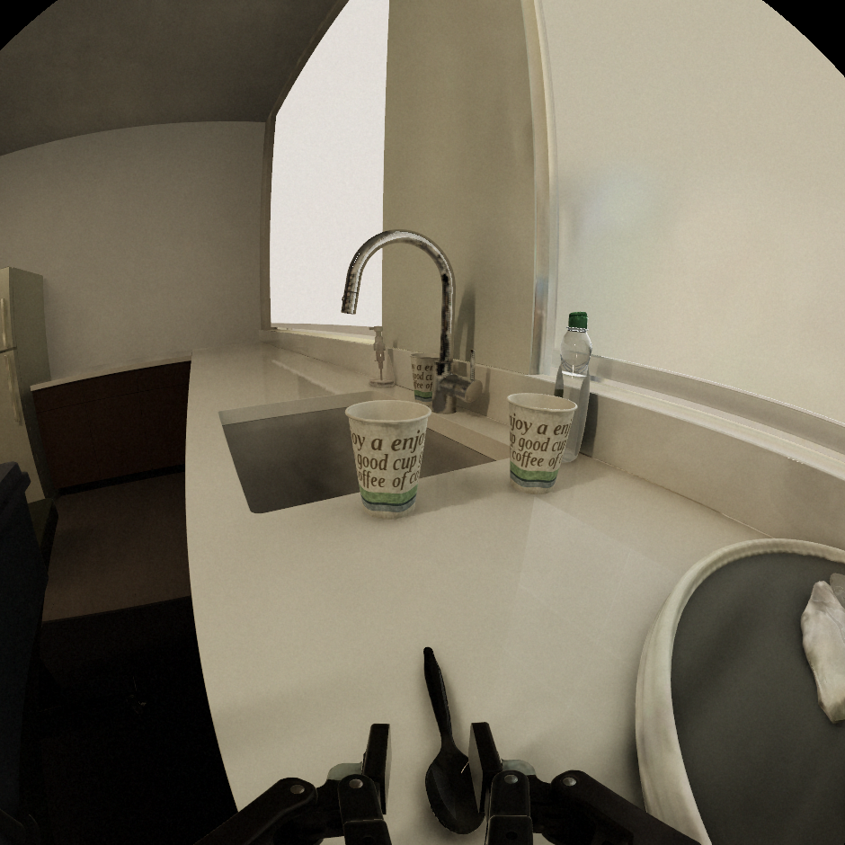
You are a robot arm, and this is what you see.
I'm teleoperating. How do I nudge the gripper in its own frame to get to the paper cup at column 388, row 462 in inches? Answer: left: 1.2, up: 5.3 and forward: 9.5
Which way is the black spoon from the hand, and how far along each of the hand's axes in inches? Answer: right: 0.3, down: 1.9 and forward: 0.5
Need to align with the patterned cup at column 536, row 424: what's my horizontal and vertical correction in inches? Answer: right: 5.4 and up: 7.1
How far above or below the gripper's pointing line is the point at column 820, row 577 in the wrist camera image in inches? Answer: up: 0.3
Along the hand's own axes, what displacement gets it to the point at column 366, row 555 in inches? Answer: left: 1.9, up: 1.8 and forward: 8.6
How far ahead, along the approach direction, is the patterned cup at column 536, row 424 from the gripper fingers in inches? Answer: 11.4
